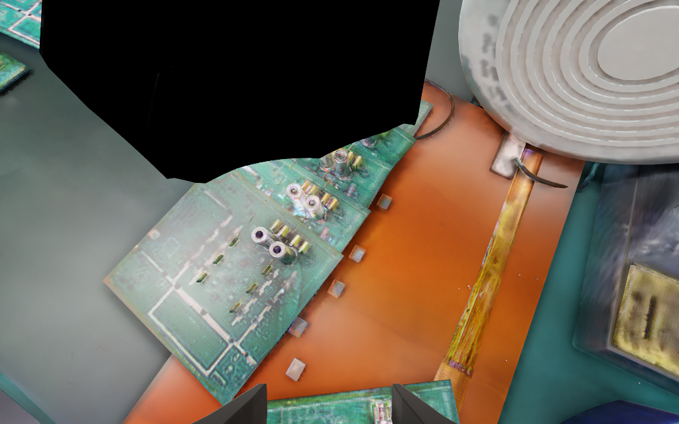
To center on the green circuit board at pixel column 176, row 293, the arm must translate left.
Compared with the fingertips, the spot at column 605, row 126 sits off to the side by 18.3 cm right.
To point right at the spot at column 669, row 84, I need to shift 18.5 cm right and 13.4 cm up.
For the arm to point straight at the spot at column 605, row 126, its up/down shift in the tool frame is 11.9 cm up.
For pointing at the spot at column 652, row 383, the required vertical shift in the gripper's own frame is down.
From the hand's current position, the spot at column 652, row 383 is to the right.
